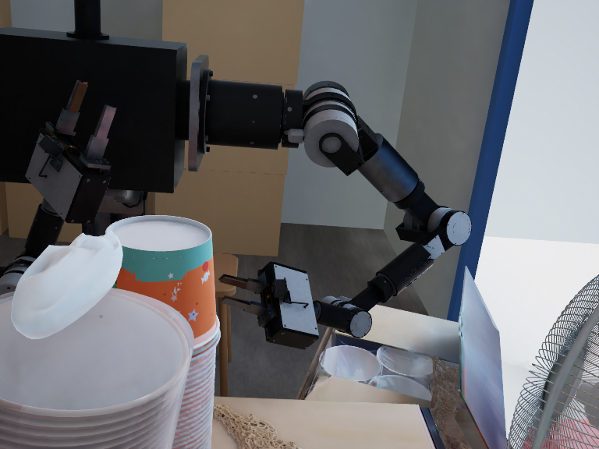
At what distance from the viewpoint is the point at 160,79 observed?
1032mm

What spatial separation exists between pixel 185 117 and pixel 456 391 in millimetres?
945

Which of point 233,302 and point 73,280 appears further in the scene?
point 233,302

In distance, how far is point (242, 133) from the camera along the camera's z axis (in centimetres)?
109.8

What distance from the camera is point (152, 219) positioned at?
2.783ft

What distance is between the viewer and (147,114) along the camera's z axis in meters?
1.051

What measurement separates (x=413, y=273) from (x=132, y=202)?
0.594 m

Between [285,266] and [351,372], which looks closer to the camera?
[285,266]

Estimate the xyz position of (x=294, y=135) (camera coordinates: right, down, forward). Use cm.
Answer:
(-0.9, -15.8, 108.4)

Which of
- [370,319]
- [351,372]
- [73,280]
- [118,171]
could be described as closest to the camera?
[73,280]

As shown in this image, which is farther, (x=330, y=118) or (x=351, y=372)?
(x=351, y=372)

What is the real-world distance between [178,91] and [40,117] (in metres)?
0.236

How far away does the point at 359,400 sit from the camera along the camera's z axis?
1.438m

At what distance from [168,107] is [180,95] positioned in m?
0.043

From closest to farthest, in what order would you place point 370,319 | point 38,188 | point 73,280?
1. point 73,280
2. point 38,188
3. point 370,319

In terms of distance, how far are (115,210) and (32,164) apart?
39.6cm

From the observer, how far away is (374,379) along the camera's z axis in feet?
5.050

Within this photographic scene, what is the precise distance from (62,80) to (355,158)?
20.34 inches

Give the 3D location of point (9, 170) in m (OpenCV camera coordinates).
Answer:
(-0.506, -0.095, 1.070)

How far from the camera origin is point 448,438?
1.242 meters

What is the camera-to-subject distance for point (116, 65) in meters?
1.020

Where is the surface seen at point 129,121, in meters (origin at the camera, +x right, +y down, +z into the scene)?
(-0.293, -0.176, 1.054)

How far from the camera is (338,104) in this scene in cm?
110.4
